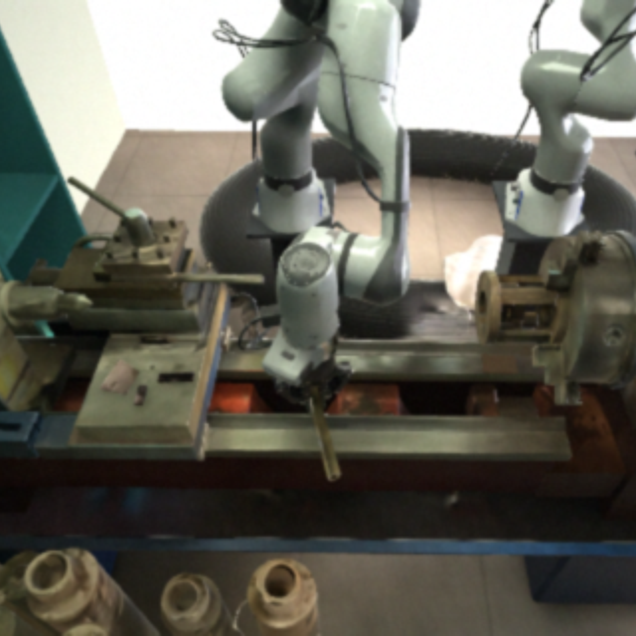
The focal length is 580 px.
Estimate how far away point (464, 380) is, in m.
1.176
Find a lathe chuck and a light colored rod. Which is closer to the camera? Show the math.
Lathe chuck: at (575, 332), depth ~ 86.4 cm
Light colored rod: at (324, 440), depth ~ 98.4 cm
Comparison: 86.4 < 98.4
Closer: lathe chuck
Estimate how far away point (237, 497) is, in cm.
127.7
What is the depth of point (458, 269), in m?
2.157
